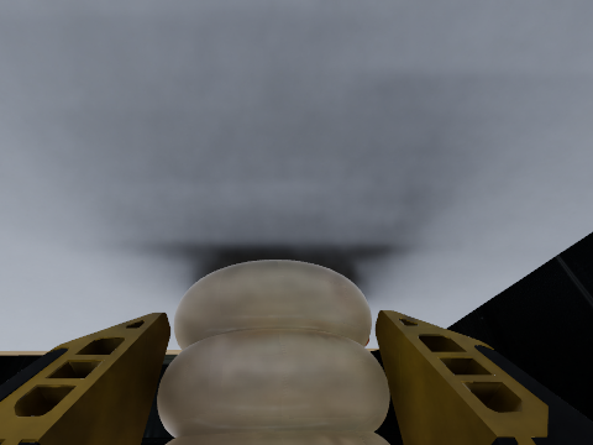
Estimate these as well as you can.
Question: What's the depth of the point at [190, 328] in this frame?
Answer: about 11.6 centimeters

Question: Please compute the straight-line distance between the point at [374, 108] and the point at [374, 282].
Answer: about 10.6 centimeters

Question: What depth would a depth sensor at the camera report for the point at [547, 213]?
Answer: about 11.5 centimeters

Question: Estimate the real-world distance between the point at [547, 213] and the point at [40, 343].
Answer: about 35.7 centimeters

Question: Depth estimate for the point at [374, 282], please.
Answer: about 15.7 centimeters

